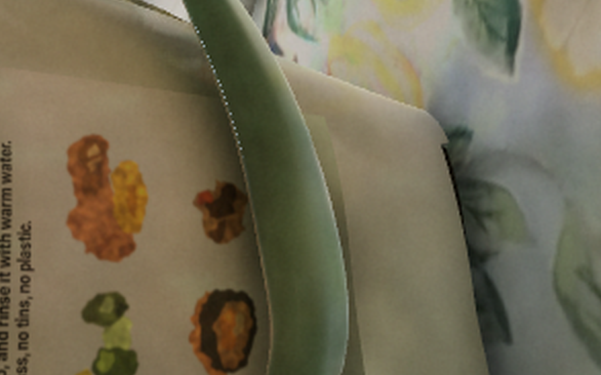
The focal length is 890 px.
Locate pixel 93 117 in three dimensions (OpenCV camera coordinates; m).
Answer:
(-0.049, -0.017, 0.209)

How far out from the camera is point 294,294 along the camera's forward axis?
0.631 ft

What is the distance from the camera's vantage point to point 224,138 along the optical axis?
228 millimetres

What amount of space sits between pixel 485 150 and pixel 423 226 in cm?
3.2

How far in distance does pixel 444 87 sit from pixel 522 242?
6.3 centimetres

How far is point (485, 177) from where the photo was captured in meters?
0.269

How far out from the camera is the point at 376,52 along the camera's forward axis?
1.072 feet

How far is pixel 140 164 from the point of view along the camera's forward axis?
210 mm

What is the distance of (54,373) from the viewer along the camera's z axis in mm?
187

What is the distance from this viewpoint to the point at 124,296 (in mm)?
198

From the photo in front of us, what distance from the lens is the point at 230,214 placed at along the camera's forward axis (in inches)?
8.65

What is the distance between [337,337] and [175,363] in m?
0.038

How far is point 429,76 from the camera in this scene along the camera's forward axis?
0.975ft

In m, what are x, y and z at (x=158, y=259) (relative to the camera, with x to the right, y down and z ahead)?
(-0.033, 0.017, 0.205)

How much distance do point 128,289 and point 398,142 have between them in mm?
104

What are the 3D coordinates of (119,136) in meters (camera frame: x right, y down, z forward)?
(-0.043, -0.012, 0.210)

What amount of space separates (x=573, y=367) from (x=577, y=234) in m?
0.034
